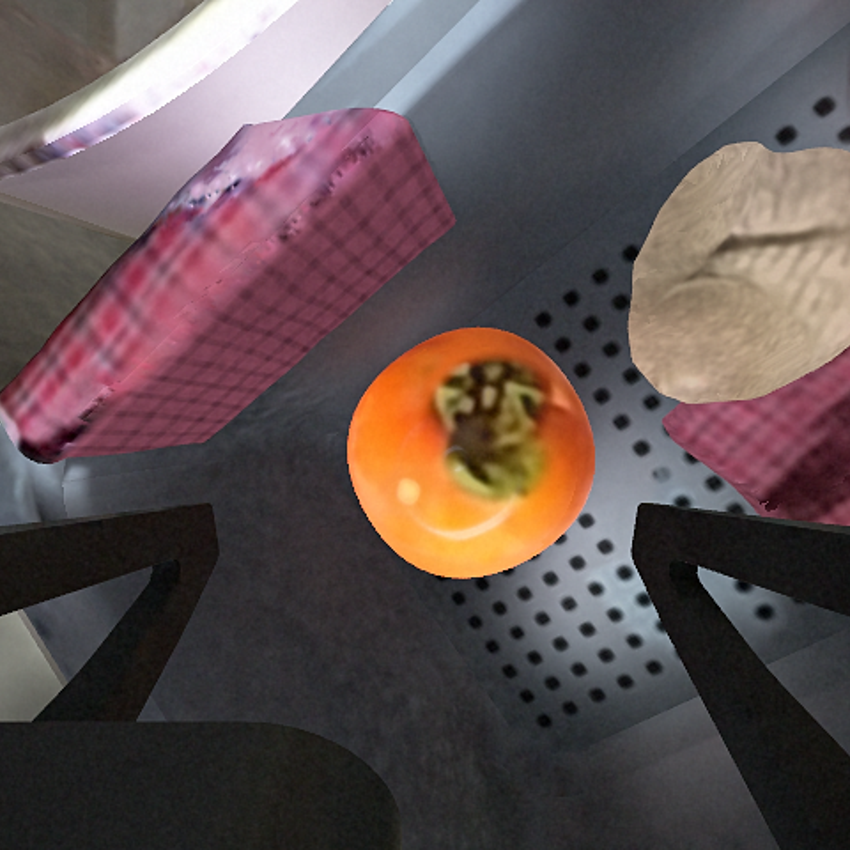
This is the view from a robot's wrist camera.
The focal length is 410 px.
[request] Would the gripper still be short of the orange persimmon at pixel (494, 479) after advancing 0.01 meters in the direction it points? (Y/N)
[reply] Y
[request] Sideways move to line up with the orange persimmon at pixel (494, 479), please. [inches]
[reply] 0.8 inches right
